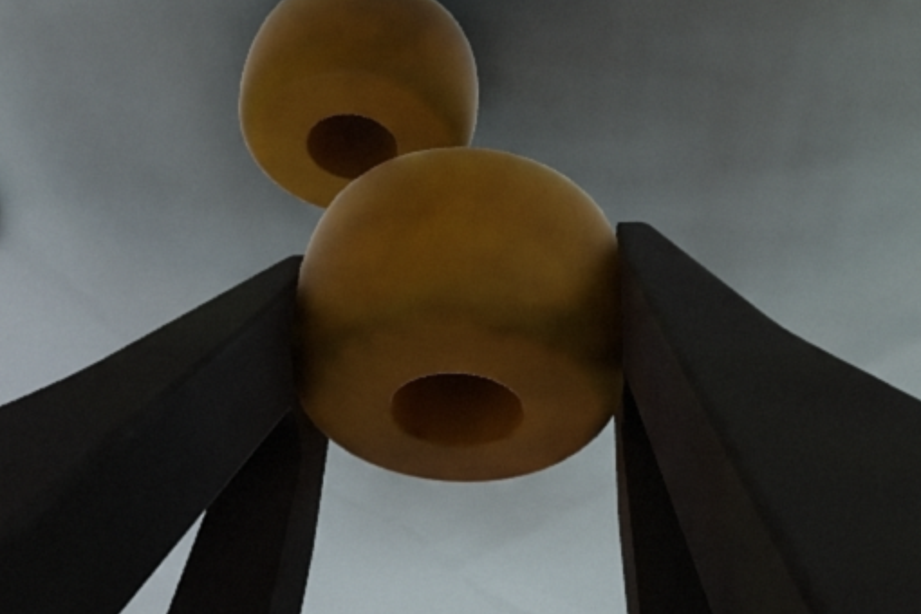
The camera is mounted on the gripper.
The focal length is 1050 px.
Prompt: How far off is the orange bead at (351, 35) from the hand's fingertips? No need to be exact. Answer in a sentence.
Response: The distance from the fingertips to the orange bead at (351, 35) is 0.04 m.

